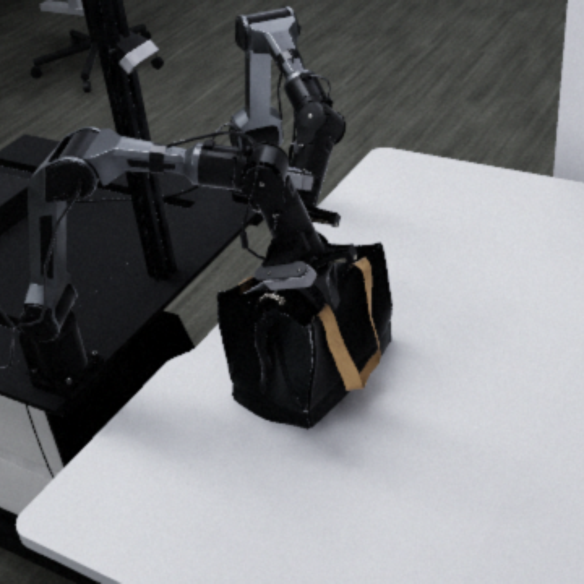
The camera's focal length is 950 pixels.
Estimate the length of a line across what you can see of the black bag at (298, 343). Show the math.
Real size ~ 27.6 cm
Edges: (225, 358), (390, 325)
Size in the image = sqrt((390 - 225)**2 + (358 - 325)**2) = 168 px
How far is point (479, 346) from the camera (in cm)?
153.8
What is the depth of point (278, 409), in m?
1.43
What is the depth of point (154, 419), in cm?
147.6
